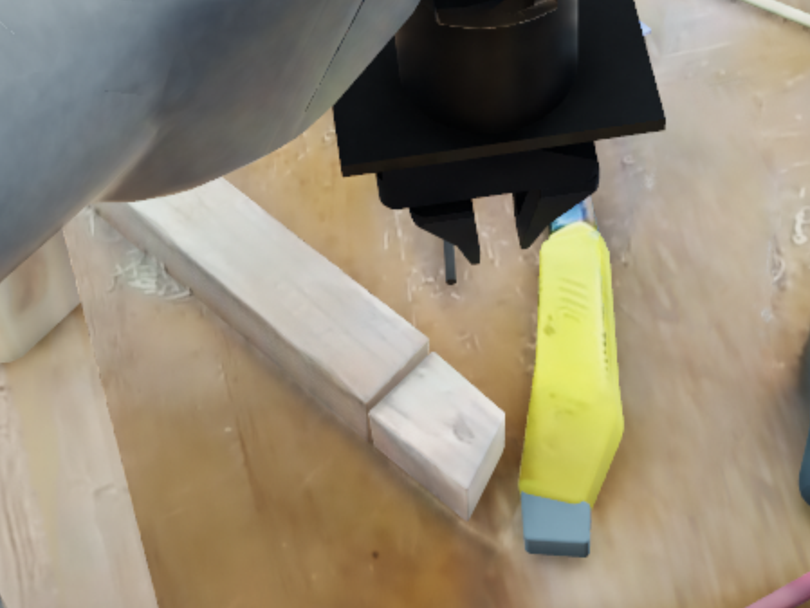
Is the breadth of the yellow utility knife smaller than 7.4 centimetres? yes
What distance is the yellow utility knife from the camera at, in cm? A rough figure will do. 71
